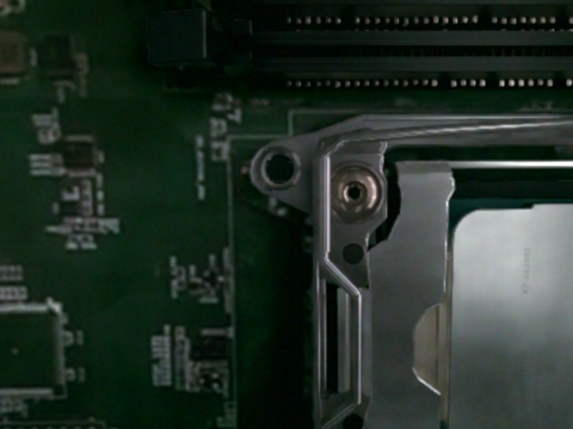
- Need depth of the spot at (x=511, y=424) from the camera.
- approx. 8.8 cm
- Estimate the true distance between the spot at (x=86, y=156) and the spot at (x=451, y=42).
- approx. 6.4 cm
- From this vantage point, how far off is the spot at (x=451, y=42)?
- approx. 8.4 cm
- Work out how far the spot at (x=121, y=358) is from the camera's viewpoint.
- approx. 9.2 cm
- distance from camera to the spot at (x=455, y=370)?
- approx. 8.6 cm
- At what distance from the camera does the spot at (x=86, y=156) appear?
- approx. 8.9 cm
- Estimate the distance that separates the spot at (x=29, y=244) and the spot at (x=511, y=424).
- approx. 8.8 cm
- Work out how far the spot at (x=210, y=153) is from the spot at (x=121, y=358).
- approx. 4.0 cm
